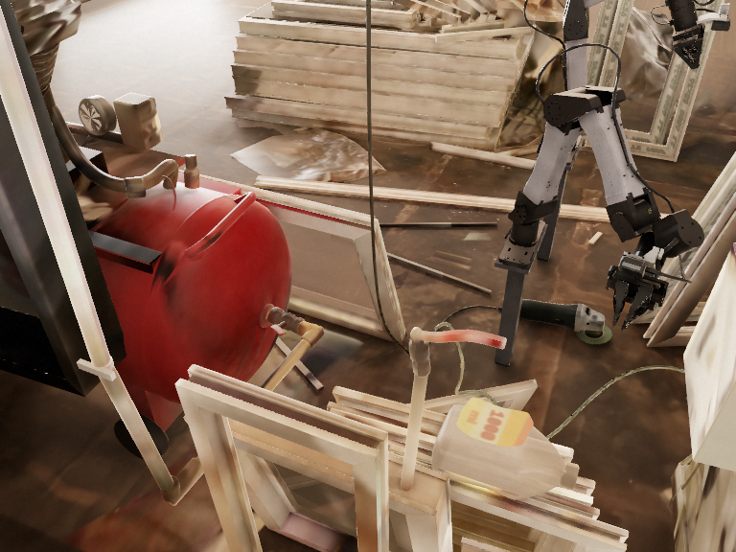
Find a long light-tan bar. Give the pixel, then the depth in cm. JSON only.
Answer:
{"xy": [468, 203], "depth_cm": 242.4}

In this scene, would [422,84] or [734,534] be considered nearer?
[734,534]

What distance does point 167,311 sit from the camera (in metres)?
1.187

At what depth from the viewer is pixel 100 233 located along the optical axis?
1260 mm

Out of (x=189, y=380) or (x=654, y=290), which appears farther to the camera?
(x=654, y=290)

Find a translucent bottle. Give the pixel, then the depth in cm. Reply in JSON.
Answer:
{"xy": [514, 449], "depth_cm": 87.8}

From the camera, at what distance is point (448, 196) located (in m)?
2.446

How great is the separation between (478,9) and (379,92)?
54.3 centimetres

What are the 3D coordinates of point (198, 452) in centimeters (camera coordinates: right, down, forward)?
(-24.8, 25.9, 91.6)

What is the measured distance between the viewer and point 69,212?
1.042 m

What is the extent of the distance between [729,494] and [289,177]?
6.535 feet

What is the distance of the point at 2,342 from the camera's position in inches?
50.87

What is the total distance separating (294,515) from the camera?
1.348m

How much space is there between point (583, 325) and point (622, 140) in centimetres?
77.2

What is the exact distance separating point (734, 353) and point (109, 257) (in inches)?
42.25

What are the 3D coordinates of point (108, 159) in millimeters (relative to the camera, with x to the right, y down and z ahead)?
(-597, -268, 1438)

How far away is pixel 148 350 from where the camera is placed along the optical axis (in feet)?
3.984

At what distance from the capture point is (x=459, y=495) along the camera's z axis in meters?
0.899

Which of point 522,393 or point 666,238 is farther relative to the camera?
point 522,393
